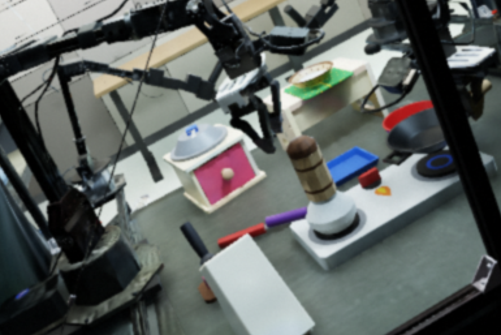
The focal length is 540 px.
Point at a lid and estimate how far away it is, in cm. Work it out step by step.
Position in the image: (197, 134)
Edge pixels: (170, 153), (225, 126)
Size in the image = √((225 − 170)² + (153 − 126)²) = 61 px
Actual size ≈ 13.2 cm
Depth = focal length × actual size ÷ size in the image = 540 × 13.2 ÷ 61 = 116.9 cm
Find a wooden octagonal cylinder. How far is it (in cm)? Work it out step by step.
Position in the image: (312, 174)
Edge pixels: (300, 183), (329, 170)
Size in the image = √((329 − 300)² + (183 − 170)²) = 32 px
Actual size ≈ 4.5 cm
Depth = focal length × actual size ÷ size in the image = 540 × 4.5 ÷ 32 = 75.9 cm
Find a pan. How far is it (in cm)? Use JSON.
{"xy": [422, 134], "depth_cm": 84.6}
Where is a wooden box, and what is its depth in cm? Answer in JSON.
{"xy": [228, 174], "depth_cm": 108.7}
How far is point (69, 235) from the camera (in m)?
0.889
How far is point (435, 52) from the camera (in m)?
0.526
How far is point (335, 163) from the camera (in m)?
1.035
